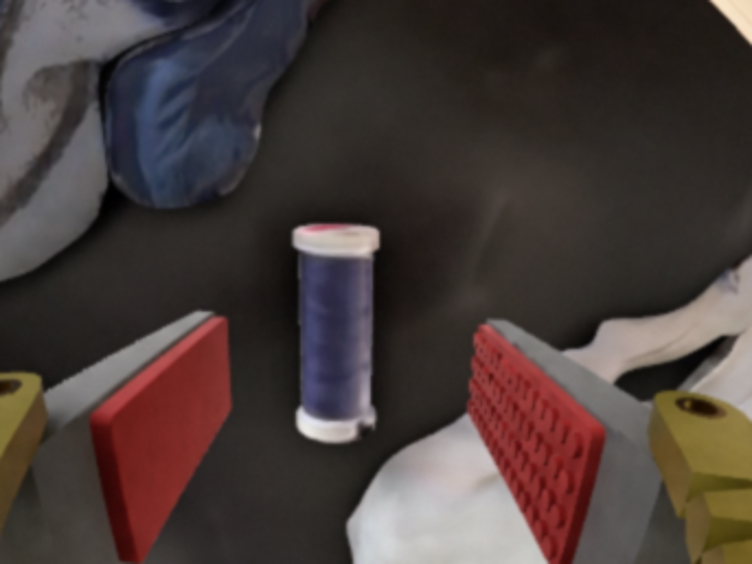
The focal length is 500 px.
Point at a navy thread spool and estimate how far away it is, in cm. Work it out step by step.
Pixel: (332, 347)
Endpoints: (336, 223), (336, 442)
Apparent size = 442 - 223 = 219 px
Real size: about 5.9 cm
Depth = focal length * real size / apparent size = 500 * 5.9 / 219 = 13.5 cm
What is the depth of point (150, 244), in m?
0.141
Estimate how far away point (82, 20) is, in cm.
10.0
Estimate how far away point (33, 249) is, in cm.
13.2
